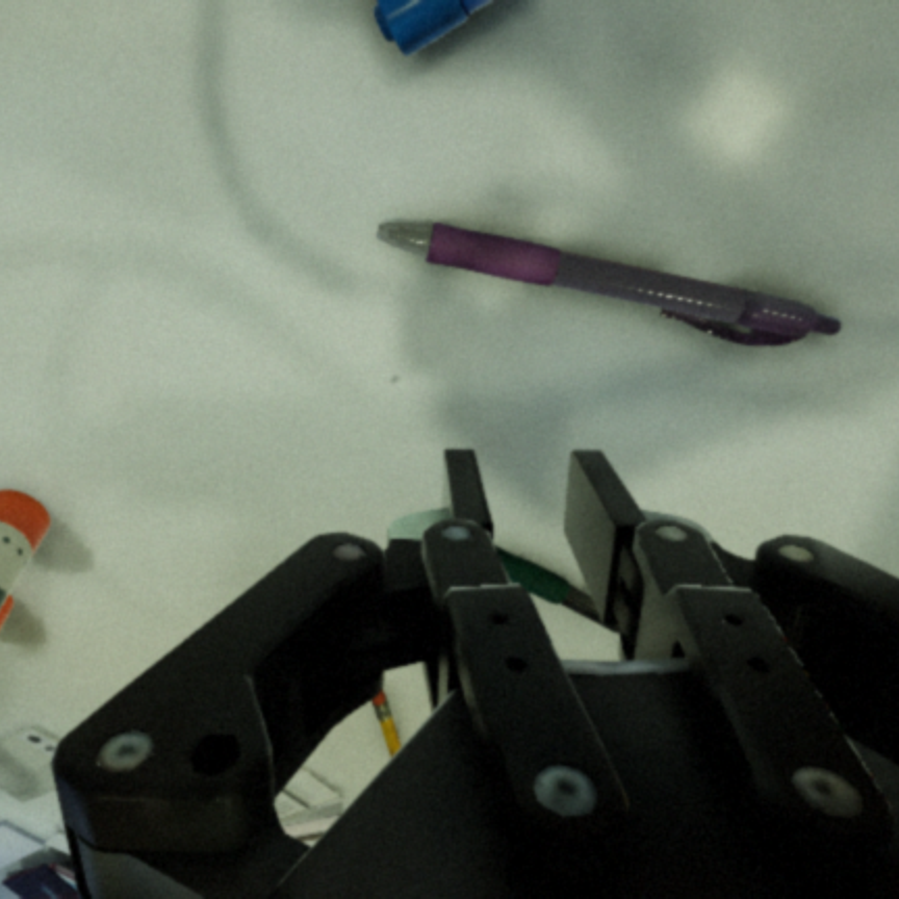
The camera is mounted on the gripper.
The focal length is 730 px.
What's the approach distance from the fingertips to the purple pen at (764, 313)? In cm, please. Leave out the unit.
6.1
What's the left-right and up-down distance between where the gripper is pointing and the purple pen at (764, 313)? In cm, please. Leave out the unit. Use signs: + is left and up.
(-8.0, 2.9)
is point (302, 200) left of the jaws
Return a boolean.
True
How far forward until the jaws are level with point (302, 200)? In cm, please. Leave out the unit.
7.1
